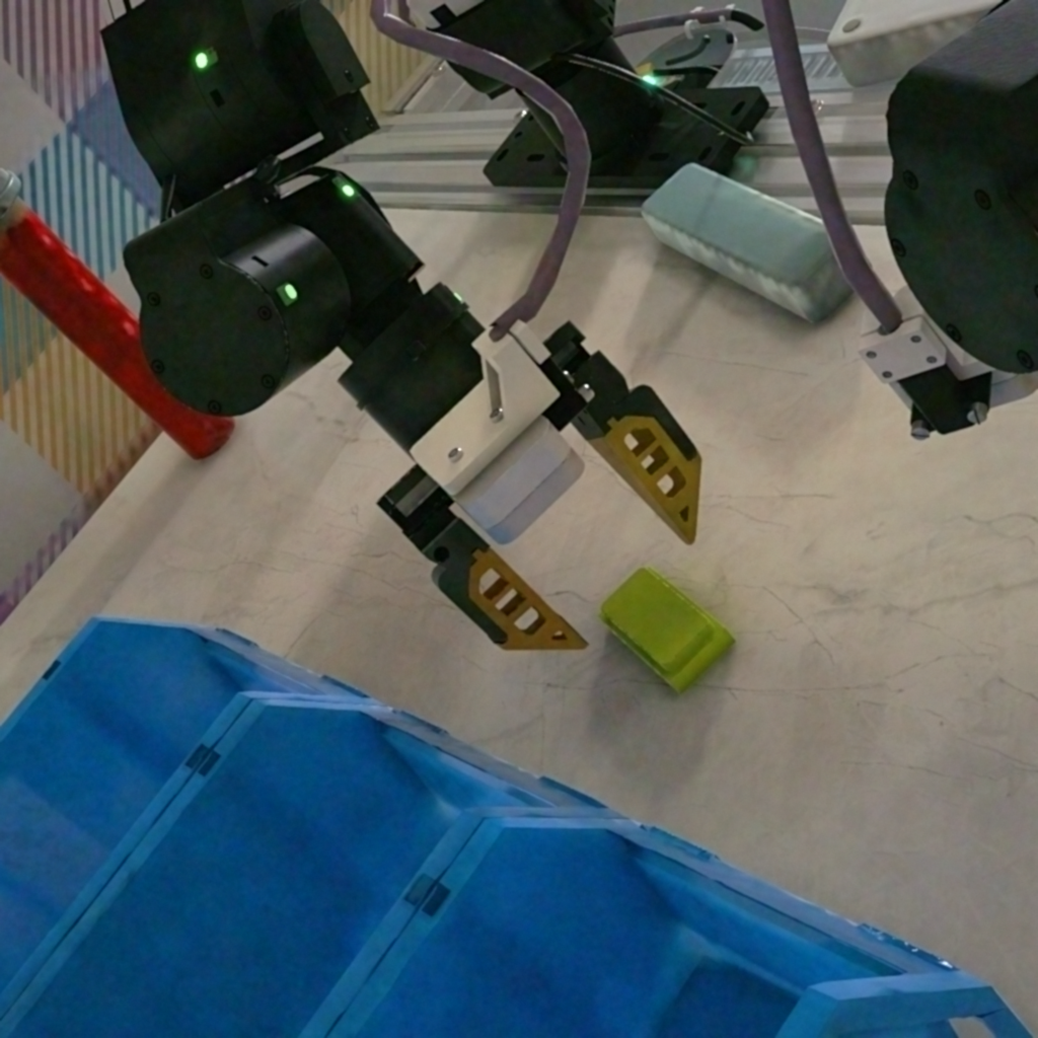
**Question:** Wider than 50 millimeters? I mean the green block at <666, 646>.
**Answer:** No.

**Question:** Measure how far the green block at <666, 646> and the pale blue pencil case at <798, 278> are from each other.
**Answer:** Just about 200 millimeters.

